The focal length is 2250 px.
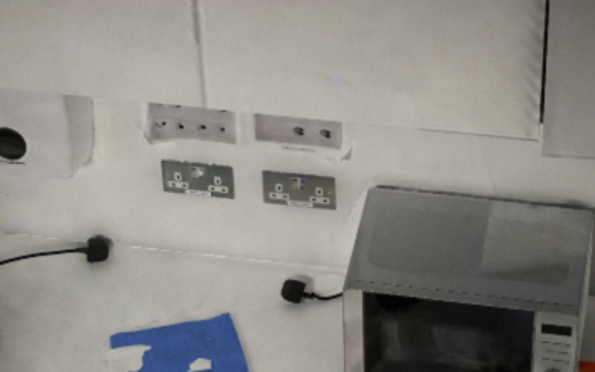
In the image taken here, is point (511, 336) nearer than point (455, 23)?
No

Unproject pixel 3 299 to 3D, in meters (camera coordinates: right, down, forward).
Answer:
(-0.591, 0.228, 4.530)

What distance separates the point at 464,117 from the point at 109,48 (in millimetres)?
626

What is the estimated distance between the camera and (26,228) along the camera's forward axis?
15.276ft

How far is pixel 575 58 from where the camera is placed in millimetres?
3683

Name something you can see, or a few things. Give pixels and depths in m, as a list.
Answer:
- grey microwave (430, 325): 4.177 m
- black power plug (295, 291): 4.472 m

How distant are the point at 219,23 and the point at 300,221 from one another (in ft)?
2.523

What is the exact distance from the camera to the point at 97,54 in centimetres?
392.2

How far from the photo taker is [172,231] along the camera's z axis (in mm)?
4583

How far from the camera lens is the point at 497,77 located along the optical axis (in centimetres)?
378.6

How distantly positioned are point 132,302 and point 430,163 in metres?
0.674

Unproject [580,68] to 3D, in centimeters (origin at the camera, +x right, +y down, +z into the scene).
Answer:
(46.4, -19.3, 369.5)

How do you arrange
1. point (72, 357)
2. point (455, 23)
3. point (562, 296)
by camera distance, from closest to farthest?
point (455, 23), point (562, 296), point (72, 357)

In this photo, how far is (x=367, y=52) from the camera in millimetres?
3804

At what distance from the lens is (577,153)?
381.8 centimetres

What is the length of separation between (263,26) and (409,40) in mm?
248

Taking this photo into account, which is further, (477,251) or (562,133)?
(477,251)

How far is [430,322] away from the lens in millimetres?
4172
